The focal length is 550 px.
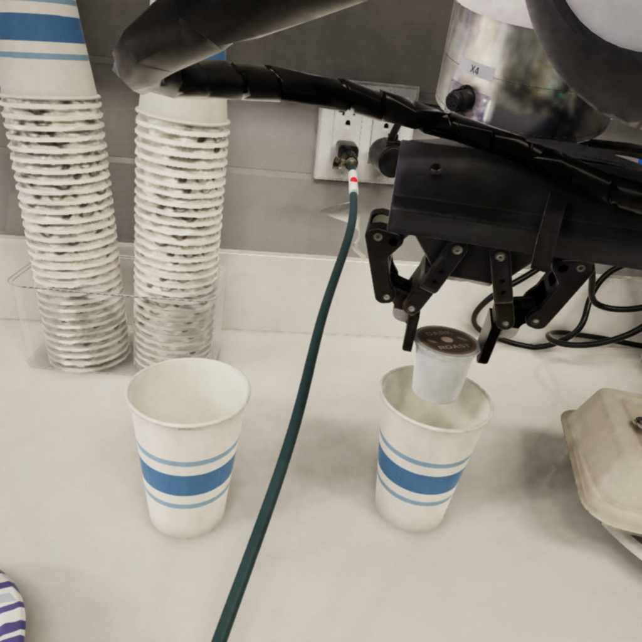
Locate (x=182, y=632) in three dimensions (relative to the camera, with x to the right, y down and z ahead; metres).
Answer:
(-0.088, 0.198, 0.348)

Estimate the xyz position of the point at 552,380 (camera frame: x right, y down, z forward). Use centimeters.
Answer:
(29.7, 7.7, 70.2)

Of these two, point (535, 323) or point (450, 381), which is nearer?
point (535, 323)

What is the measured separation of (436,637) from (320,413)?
0.845 feet

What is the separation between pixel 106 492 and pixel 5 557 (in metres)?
0.083

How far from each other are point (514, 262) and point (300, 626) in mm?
273

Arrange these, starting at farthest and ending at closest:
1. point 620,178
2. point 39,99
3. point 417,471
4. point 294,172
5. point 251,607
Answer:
point 294,172, point 39,99, point 417,471, point 251,607, point 620,178

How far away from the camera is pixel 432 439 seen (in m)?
0.390

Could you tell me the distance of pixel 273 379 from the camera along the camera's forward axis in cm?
63.3

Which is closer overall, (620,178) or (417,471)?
(620,178)

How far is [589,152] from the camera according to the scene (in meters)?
0.239

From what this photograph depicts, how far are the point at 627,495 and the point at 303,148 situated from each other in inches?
19.18

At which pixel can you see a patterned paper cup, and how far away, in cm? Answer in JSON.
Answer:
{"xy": [179, 452], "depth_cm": 36.8}

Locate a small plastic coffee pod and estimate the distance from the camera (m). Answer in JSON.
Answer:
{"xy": [445, 347], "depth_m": 0.391}

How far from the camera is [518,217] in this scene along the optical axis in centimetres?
21.9

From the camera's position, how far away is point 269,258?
0.696m

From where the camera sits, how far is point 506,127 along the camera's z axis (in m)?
0.253

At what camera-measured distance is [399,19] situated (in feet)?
1.990

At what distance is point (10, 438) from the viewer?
19.47 inches
